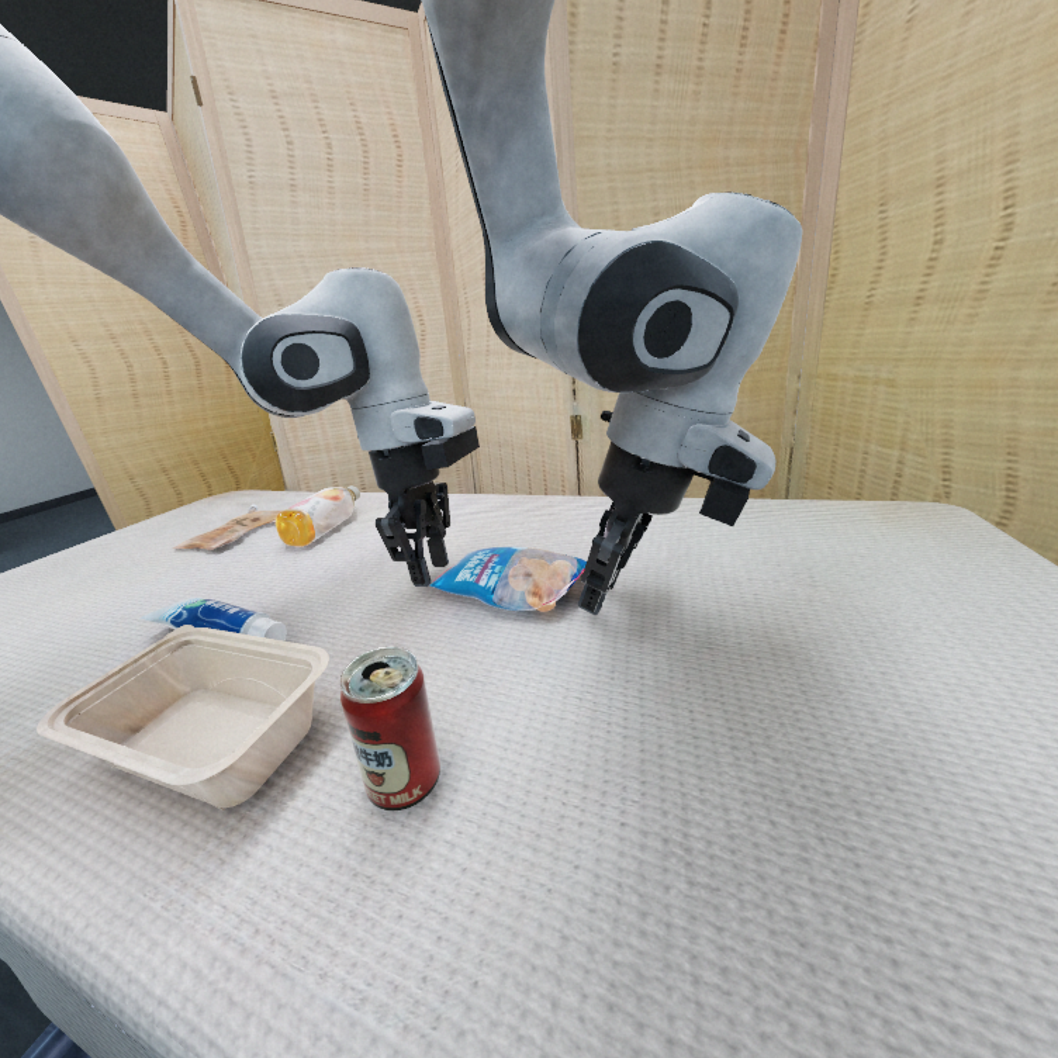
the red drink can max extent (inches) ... 3.9
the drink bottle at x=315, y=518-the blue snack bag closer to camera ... blue snack bag
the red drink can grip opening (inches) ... 2.0
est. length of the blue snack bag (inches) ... 6.1
